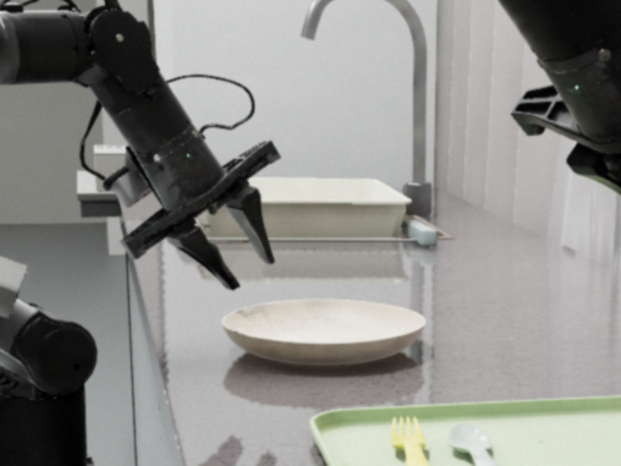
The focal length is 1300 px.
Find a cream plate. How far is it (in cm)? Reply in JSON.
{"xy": [360, 329], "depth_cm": 133.1}
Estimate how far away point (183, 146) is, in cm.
111.3
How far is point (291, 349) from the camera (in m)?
1.17
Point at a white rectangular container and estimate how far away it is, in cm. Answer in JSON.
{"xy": [316, 221], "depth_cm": 190.9}
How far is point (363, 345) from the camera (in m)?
1.18
